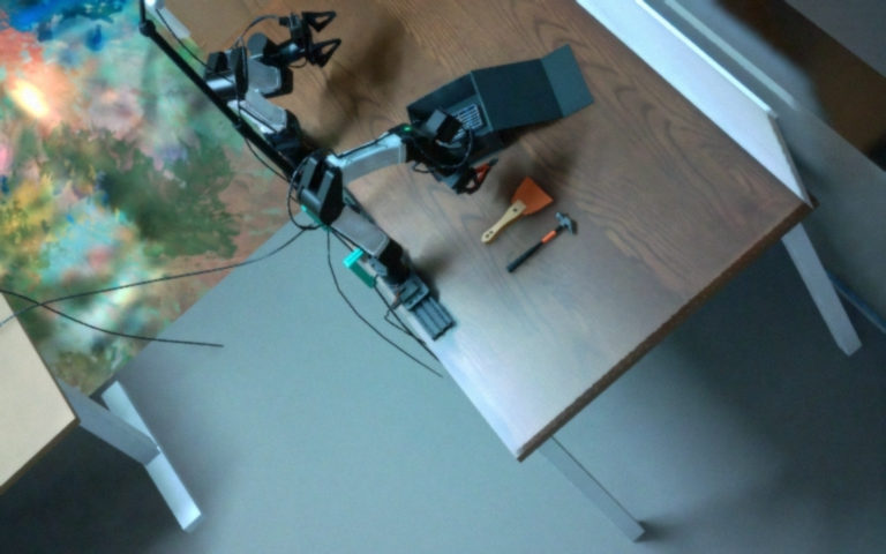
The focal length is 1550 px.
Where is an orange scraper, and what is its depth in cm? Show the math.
Pixel: (534, 199)
Opposite edges: (484, 244), (540, 188)
Apparent span = sqrt((540 - 484)^2 + (244 - 188)^2) = 79 px
Actual span ≈ 18.3 cm
Depth = focal length * actual span / apparent span = 1550 * 18.3 / 79 = 359.1 cm
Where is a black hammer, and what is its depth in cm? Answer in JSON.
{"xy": [512, 266], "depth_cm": 353.3}
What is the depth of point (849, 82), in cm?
258.4
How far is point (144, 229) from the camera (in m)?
4.656
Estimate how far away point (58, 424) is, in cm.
395.0
